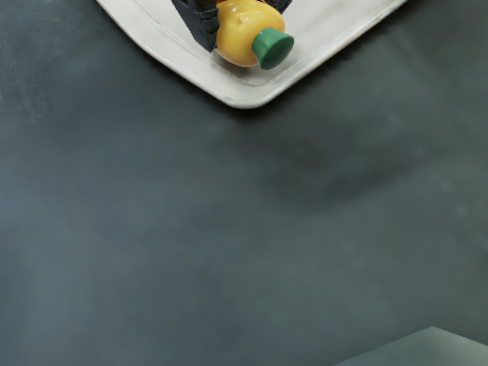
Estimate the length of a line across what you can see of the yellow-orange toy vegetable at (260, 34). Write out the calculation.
Physical span ≈ 3.7 cm
Edges: (217, 33), (291, 35)
Span in pixels = √((291 − 217)² + (35 − 33)²) = 74 px
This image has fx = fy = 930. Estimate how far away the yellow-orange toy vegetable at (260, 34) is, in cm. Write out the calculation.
Depth = focal length × physical span / span in pixels = 930 × 3.7 / 74 = 46.5 cm
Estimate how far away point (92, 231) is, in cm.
43.6
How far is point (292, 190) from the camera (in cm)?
43.5
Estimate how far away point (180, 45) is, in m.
0.489
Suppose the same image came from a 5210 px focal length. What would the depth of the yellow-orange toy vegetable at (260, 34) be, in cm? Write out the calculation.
Depth = focal length × physical span / span in pixels = 5210 × 3.7 / 74 = 260.5 cm
